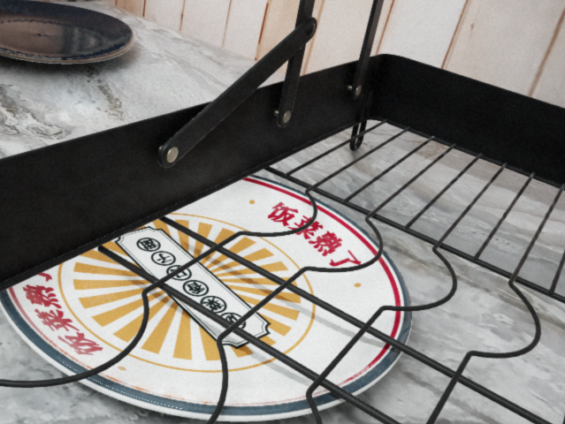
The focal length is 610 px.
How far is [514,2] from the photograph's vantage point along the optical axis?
0.514 metres

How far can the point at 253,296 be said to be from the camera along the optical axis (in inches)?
10.71

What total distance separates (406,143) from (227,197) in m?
0.217

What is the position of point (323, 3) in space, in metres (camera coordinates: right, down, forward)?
(0.041, -0.208, 0.608)

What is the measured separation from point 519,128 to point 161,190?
263mm

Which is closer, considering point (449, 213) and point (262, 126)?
point (262, 126)

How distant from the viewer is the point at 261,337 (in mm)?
249

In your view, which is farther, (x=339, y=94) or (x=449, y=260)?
(x=339, y=94)

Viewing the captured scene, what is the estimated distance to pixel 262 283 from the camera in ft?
0.925

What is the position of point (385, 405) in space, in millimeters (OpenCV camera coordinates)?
(38, 73, 242)

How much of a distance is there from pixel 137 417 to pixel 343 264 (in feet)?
0.425

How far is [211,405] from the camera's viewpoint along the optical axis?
0.196m

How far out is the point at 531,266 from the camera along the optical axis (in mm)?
365

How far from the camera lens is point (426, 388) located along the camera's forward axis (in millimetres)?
256

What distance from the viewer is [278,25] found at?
643 mm

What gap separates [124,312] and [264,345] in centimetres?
6.3

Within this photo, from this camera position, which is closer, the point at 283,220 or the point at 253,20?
the point at 283,220
